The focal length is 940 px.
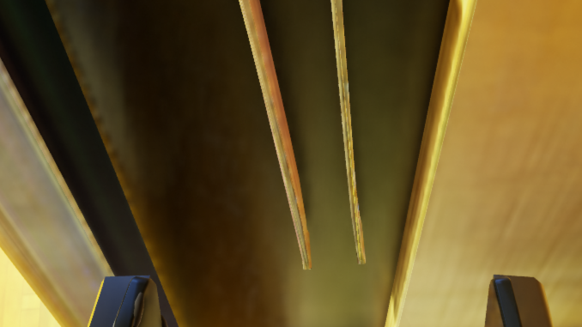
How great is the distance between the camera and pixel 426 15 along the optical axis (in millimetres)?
263

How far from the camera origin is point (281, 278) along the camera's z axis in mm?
438

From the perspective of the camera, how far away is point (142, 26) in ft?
0.858

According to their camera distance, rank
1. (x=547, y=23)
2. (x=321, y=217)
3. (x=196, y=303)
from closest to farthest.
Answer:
(x=547, y=23) → (x=321, y=217) → (x=196, y=303)

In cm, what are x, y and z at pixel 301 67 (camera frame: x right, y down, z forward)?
(0.3, -2.9, 28.3)

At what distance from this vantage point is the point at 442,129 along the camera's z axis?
0.282m

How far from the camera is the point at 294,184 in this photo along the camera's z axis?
0.317 meters

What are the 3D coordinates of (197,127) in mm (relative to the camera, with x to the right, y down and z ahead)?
(-31, -12, 311)

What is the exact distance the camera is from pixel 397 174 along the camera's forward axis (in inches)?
13.80

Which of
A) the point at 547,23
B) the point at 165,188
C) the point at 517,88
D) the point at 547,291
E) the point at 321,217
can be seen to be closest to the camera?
the point at 547,23

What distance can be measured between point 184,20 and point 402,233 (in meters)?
0.173

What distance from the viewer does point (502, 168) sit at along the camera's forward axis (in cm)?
30.9

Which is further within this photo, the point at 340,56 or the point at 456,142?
the point at 456,142

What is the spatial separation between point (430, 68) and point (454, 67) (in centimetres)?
3.4

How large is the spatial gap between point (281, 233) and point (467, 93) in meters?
0.146

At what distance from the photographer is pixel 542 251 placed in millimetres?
377

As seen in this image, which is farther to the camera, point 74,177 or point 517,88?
point 74,177

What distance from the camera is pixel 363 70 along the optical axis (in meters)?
0.287

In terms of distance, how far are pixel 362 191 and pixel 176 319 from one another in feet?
0.556

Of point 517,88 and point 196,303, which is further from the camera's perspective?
point 196,303

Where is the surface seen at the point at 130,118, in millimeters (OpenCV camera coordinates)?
(-51, -14, 305)

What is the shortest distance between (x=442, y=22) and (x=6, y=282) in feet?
4.621

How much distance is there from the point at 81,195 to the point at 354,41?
0.141 m
